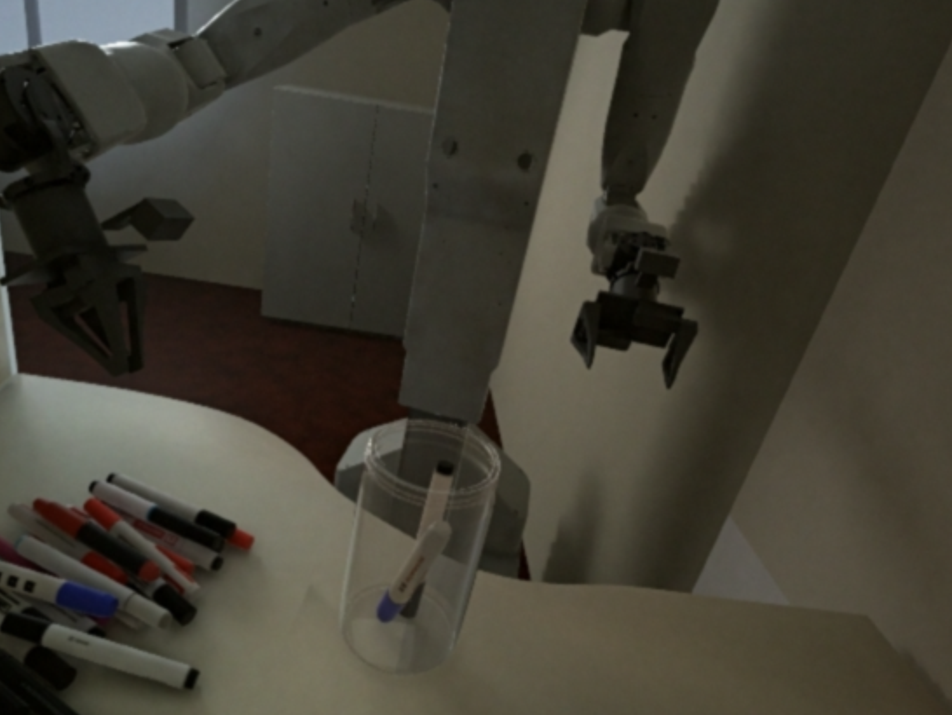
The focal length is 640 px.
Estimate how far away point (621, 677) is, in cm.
51.5
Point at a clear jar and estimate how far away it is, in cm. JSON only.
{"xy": [417, 574], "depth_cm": 43.4}
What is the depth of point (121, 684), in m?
0.444
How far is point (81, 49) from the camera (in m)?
0.578
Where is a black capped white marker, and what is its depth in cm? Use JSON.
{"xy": [190, 513], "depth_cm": 57.0}
